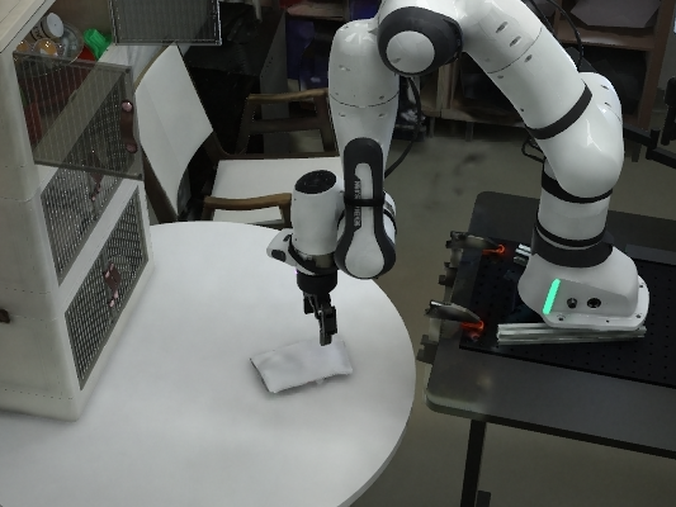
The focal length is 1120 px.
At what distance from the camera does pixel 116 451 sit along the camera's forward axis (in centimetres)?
207.7

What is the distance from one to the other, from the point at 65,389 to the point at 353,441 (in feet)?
1.784

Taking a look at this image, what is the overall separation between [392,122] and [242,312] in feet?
2.455

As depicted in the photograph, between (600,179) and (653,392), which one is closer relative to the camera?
(600,179)

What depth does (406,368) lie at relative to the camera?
2.251m

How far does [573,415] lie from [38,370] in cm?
96.1

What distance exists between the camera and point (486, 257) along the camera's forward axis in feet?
6.899

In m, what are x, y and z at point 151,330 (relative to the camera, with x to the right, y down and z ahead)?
(-0.387, 0.159, 2.323)

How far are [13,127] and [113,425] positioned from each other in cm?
67.7

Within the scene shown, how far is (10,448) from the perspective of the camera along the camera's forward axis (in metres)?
2.080

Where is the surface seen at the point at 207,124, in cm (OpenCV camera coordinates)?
(-38.5, -38.0, 330.5)

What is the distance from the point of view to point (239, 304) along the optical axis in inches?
93.90

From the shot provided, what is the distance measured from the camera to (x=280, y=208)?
9.417 ft

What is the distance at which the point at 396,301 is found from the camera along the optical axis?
11.443 feet

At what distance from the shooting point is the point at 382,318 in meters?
2.359

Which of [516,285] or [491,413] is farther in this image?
[516,285]

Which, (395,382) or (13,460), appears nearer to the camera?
(13,460)
